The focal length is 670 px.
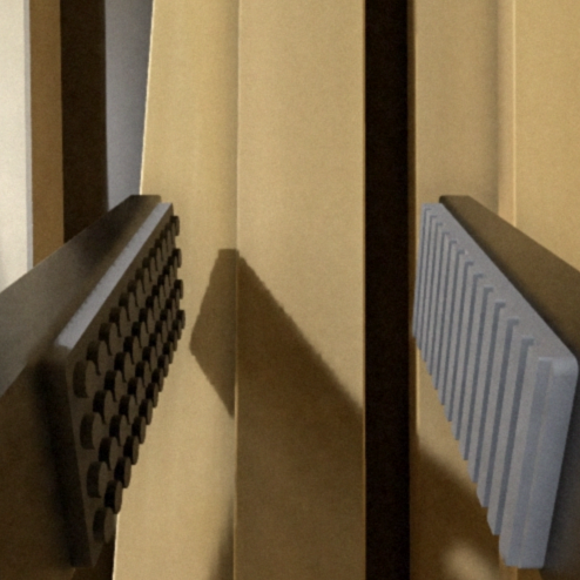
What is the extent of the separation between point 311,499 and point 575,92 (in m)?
0.089

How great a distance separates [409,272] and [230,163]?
0.145 ft

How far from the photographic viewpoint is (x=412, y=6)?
0.140 metres

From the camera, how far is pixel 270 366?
11.4cm

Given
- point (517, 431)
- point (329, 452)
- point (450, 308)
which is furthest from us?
point (329, 452)

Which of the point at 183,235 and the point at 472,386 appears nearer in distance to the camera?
the point at 472,386

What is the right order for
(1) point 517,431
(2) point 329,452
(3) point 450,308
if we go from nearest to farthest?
(1) point 517,431
(3) point 450,308
(2) point 329,452

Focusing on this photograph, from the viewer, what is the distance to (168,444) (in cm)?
12.2

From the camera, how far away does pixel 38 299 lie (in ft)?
0.207

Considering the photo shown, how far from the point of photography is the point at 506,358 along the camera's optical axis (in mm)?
64

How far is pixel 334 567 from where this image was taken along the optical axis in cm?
11.1

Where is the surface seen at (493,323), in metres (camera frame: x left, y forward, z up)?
(-0.020, 0.067, -0.003)

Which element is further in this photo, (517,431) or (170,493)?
(170,493)

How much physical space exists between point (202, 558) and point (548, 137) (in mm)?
100

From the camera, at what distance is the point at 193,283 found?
0.124m

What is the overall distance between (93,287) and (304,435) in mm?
56

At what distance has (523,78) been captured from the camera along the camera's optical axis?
12.7cm

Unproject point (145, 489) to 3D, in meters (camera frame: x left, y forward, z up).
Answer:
(0.026, 0.121, -0.036)

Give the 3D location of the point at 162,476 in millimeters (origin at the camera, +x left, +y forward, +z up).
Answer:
(23, 121, -34)

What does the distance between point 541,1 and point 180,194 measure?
0.253 ft

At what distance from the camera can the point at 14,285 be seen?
2.62 inches

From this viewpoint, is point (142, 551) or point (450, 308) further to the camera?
point (142, 551)
